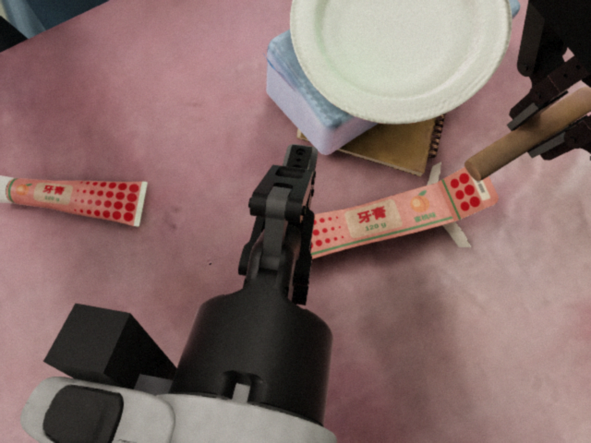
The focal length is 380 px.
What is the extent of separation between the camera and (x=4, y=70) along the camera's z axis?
0.460m

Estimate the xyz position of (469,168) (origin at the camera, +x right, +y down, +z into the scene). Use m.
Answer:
(0.123, -0.038, 0.268)

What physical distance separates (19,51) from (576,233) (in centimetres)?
67.6

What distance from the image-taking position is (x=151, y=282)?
0.411 metres

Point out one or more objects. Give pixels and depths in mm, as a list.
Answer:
- pink toothpaste tube [97, 199]: 413 mm

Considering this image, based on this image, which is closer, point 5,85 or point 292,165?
point 292,165

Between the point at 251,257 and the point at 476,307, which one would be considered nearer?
the point at 251,257

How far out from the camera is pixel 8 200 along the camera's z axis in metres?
0.412

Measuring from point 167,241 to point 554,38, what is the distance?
0.376 m

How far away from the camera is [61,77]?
45.5 centimetres

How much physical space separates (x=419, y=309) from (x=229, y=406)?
0.296 meters

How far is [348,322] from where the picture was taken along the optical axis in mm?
394

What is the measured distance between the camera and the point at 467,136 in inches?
16.50

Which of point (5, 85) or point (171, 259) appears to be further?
point (5, 85)

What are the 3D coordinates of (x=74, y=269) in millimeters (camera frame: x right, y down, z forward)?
(-245, 54, 418)

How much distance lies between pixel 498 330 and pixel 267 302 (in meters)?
0.315

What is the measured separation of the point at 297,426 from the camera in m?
0.145

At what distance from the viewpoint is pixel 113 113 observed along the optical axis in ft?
1.459
